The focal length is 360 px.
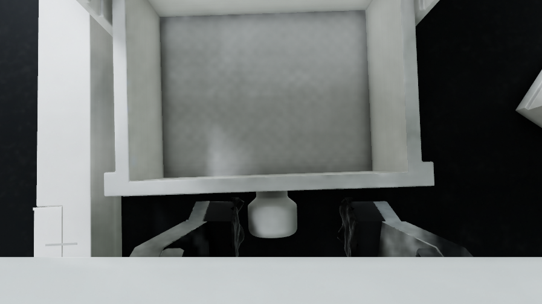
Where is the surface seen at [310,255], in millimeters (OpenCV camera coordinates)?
(17, 46, 158)

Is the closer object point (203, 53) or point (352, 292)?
point (352, 292)

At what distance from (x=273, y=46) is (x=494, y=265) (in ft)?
0.391

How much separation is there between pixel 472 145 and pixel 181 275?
145 mm

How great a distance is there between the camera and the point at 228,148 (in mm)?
159

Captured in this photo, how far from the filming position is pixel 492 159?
164 millimetres

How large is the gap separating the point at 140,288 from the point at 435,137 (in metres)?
0.142

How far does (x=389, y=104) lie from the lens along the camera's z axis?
136mm

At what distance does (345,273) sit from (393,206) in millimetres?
94

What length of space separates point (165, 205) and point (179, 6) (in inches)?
3.38

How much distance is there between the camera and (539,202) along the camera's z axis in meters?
0.162

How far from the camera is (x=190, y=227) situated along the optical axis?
10.9 cm

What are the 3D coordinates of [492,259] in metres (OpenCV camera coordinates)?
(0.050, 0.024, 0.082)

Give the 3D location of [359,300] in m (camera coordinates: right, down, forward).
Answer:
(0.017, 0.028, 0.068)

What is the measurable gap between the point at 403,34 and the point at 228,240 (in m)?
0.090

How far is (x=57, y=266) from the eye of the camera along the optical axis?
0.076 meters

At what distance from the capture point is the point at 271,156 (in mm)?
159

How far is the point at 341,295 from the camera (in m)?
0.069

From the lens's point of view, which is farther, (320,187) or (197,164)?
(197,164)

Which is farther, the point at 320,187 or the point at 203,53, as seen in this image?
the point at 203,53

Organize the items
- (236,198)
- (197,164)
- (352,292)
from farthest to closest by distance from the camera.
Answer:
(197,164)
(236,198)
(352,292)

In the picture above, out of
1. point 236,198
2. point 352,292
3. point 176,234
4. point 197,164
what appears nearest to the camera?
point 352,292

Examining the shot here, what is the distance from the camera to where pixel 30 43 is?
0.167 m
